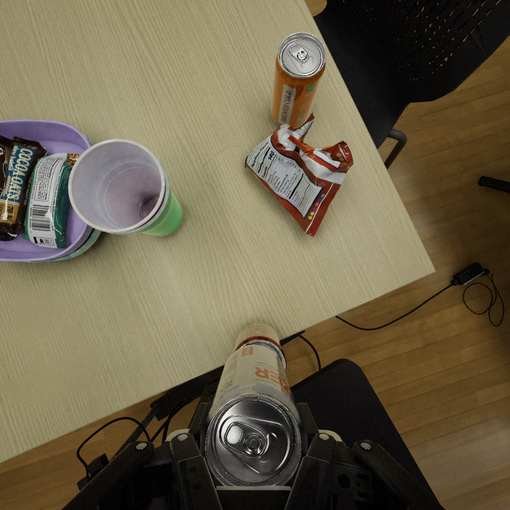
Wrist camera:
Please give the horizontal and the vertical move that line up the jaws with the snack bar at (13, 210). 29.7 cm to the left / 17.3 cm up
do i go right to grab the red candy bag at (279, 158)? yes
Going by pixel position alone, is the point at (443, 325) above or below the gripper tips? above
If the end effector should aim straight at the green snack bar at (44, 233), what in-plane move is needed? 27.0 cm to the left / 14.8 cm up
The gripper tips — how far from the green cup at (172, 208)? 23.0 cm
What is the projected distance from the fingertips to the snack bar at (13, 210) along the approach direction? 13.0 cm
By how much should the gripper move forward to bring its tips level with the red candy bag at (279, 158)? 12.5 cm
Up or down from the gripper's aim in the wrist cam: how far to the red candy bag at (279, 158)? 23.8 cm up
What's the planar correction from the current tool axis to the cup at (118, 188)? 16.2 cm to the left / 19.8 cm up
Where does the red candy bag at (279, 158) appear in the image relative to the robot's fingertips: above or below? above
